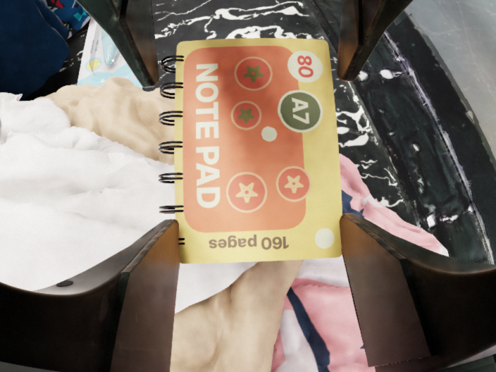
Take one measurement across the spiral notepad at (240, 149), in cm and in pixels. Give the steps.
True span ≈ 8.4 cm
Edge pixels: (162, 153), (338, 146)
Apparent span = √((338 − 162)² + (153 − 146)²) = 176 px
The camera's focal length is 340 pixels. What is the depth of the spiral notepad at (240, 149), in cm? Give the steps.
Depth = focal length × true span ÷ apparent span = 340 × 8.4 ÷ 176 = 16.2 cm
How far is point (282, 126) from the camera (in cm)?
15.2
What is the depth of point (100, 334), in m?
0.074
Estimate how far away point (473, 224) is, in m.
0.296
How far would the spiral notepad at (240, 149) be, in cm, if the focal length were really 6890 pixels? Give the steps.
Depth = focal length × true span ÷ apparent span = 6890 × 8.4 ÷ 176 = 328.8 cm
